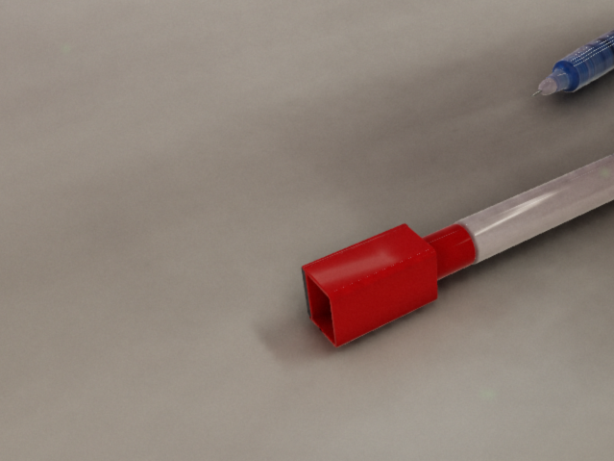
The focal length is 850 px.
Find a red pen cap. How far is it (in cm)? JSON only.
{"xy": [407, 262], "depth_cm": 16.1}
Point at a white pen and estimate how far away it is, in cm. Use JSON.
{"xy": [523, 214], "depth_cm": 17.7}
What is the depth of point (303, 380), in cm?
15.6
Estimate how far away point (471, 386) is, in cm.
15.3
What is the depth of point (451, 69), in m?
0.26
